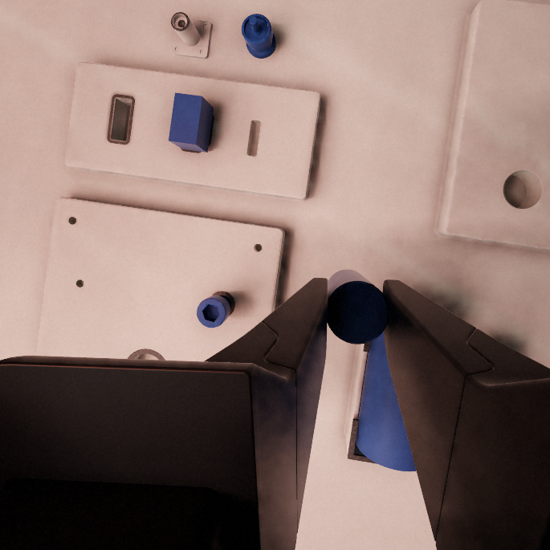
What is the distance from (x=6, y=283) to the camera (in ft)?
0.699

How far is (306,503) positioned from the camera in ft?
0.672

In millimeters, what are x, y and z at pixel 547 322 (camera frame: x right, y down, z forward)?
(131, 22, 178)

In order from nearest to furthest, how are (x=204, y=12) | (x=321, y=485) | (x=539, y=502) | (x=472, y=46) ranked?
(x=539, y=502) < (x=472, y=46) < (x=204, y=12) < (x=321, y=485)

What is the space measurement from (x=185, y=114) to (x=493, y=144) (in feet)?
0.441

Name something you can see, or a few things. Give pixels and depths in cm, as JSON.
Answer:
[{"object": "short blue cylinder", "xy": [364, 303], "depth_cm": 9.7}, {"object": "blue rectangular block", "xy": [188, 114], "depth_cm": 16.5}, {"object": "small blue stepped cylinder", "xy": [262, 40], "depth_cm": 16.6}]

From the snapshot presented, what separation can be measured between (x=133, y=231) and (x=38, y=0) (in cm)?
12.6

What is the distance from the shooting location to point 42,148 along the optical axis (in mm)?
202

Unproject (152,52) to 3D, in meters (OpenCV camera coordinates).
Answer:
(-0.059, -0.110, 0.188)

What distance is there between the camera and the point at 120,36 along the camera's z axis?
0.190 metres

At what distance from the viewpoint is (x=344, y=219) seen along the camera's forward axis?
0.185 m

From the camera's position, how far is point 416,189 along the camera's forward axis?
0.586ft

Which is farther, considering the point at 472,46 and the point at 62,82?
the point at 62,82

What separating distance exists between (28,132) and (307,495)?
0.750 feet

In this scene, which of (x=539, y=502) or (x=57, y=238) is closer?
(x=539, y=502)

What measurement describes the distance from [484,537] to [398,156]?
158 mm

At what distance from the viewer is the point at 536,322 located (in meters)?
0.178

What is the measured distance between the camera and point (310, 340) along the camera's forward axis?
0.071 m
